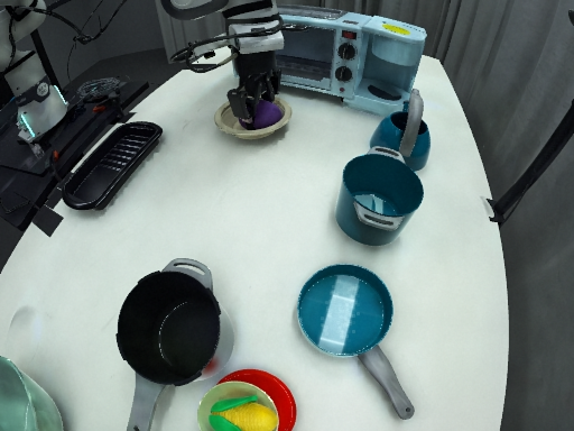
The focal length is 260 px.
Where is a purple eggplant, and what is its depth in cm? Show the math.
Position in the image: (264, 107)
Opposite edges: (255, 113), (278, 121)
Span in the image = √((278 − 255)² + (121 − 113)²) = 24 px
Physical span ≈ 4.5 cm
Depth = focal length × physical span ÷ span in the image = 260 × 4.5 ÷ 24 = 48.8 cm
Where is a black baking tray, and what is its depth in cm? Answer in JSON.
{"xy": [116, 158], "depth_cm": 48.3}
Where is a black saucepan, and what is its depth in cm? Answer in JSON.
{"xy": [174, 322], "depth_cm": 29.2}
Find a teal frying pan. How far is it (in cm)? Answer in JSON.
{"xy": [361, 319], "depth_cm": 30.0}
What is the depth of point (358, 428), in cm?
22.2
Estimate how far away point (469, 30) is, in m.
0.960
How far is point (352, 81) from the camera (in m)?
0.516
